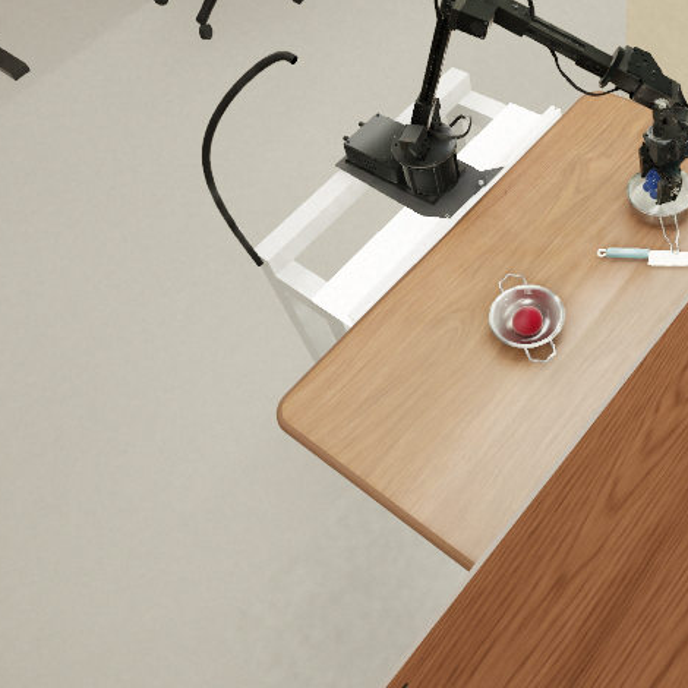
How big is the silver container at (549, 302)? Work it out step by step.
Actual size ≈ 9.8 cm
Opposite edges: (494, 301), (557, 334)
Size in the image = √((557 - 494)² + (334 - 301)²) = 71 px
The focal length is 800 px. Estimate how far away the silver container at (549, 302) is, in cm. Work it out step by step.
Depth = focal length × actual size / size in the image = 800 × 9.8 / 71 = 110.4 cm
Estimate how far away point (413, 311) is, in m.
1.13
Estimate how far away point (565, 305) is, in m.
1.09
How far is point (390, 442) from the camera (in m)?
1.01
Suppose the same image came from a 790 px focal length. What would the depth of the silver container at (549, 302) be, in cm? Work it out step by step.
Depth = focal length × actual size / size in the image = 790 × 9.8 / 71 = 109.0 cm
